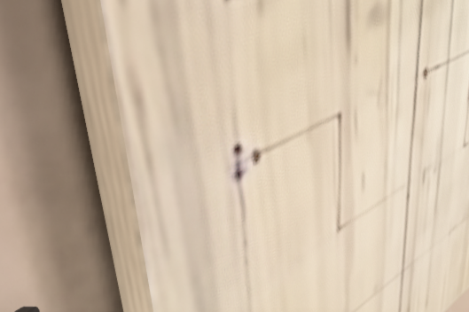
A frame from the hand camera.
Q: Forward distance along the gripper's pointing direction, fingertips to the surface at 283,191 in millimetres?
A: 71mm.
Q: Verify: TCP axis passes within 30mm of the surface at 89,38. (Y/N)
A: N.
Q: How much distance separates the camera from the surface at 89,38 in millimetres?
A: 127mm.
